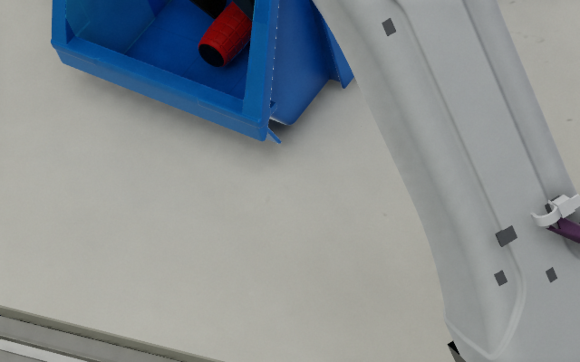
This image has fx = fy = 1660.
Prompt: What's the distance to the spot at [156, 116] from the camera position?
A: 61 cm B: 94 cm
Response: B

Prompt: Distance of the spot at [333, 166] from the lens?
A: 88 cm B: 182 cm C: 773 cm D: 375 cm
Response: A

Prompt: How far away from the viewer does the spot at [233, 23] sit?
A: 379 cm B: 46 cm C: 188 cm D: 93 cm
Response: D

